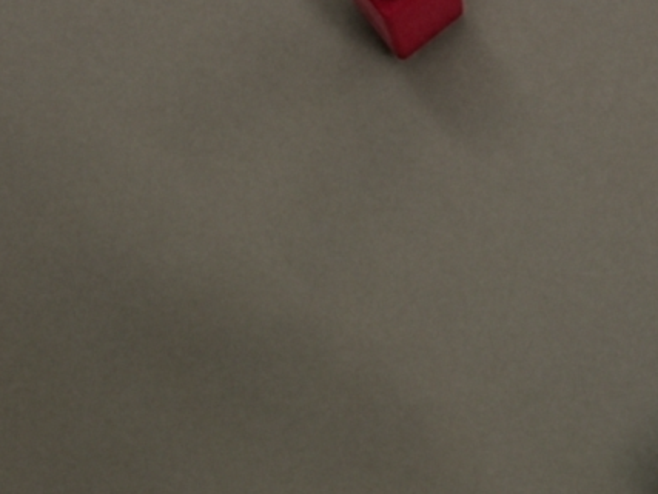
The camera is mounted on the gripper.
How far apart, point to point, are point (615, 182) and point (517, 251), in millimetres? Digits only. 44
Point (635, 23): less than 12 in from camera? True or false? true
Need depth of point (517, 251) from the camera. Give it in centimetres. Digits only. 18.6
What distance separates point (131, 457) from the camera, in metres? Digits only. 0.227
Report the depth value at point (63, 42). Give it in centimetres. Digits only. 23.1
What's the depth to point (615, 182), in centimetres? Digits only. 17.5
